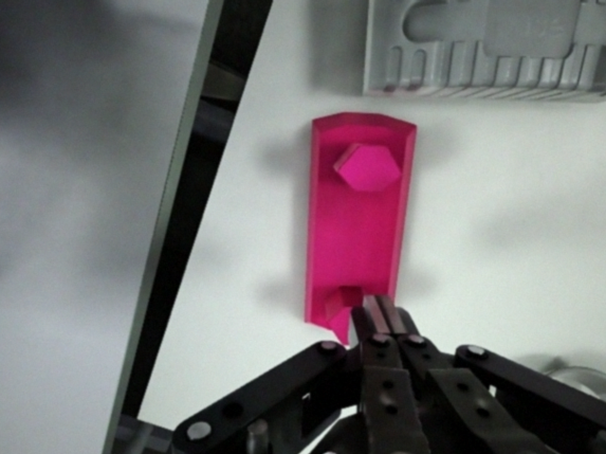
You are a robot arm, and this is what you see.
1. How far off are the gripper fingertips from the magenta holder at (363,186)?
About 67 mm straight-line.
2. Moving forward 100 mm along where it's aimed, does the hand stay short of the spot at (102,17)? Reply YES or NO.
NO
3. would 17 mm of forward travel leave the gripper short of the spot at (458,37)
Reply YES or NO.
YES
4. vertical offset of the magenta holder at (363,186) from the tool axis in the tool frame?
You'd move 56 mm up.
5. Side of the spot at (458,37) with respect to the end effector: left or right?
That's right.
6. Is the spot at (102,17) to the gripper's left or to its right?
I'd say left.
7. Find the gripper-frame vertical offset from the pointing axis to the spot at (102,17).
Moving 142 mm up aligns it.
